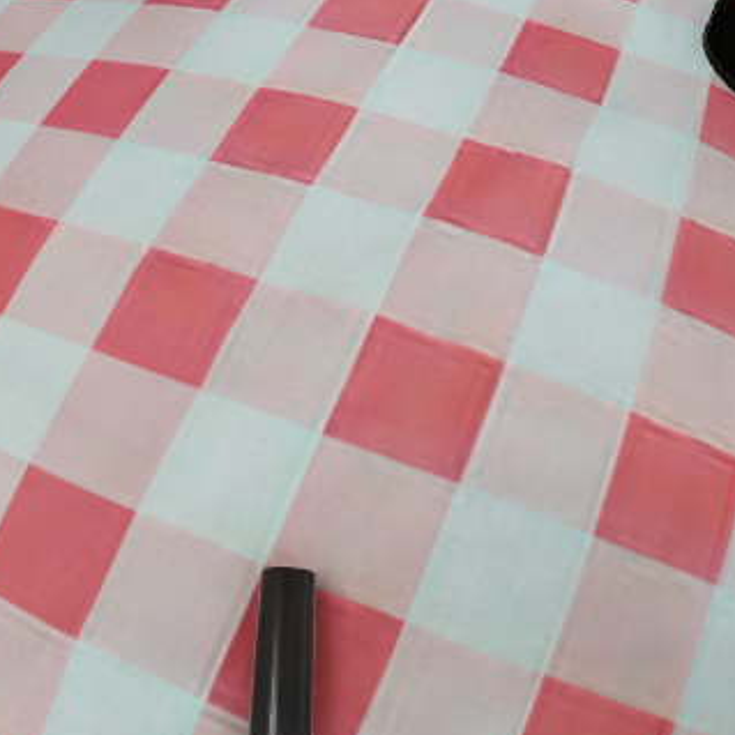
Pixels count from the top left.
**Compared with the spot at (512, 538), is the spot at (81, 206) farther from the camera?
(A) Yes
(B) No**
A

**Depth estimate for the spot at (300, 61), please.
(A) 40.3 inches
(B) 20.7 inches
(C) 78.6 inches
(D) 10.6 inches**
D

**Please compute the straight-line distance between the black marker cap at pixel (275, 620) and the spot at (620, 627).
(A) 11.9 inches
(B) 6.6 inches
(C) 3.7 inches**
C

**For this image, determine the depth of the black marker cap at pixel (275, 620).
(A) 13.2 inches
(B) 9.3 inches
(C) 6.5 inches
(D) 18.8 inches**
C

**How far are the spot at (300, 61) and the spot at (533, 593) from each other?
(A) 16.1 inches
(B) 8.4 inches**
B

